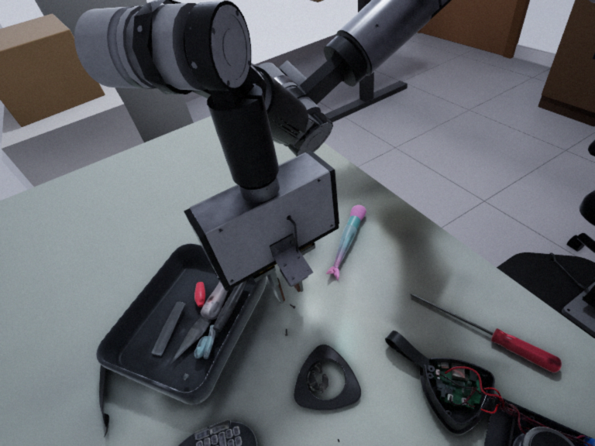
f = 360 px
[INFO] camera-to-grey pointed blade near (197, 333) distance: 45.7 cm
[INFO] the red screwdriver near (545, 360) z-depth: 37.8 cm
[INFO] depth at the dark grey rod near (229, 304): 46.6 cm
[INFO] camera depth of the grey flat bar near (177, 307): 48.7 cm
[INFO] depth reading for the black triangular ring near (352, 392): 39.0 cm
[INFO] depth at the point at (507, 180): 168.6 cm
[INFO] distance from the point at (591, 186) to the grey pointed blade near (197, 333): 184.5 cm
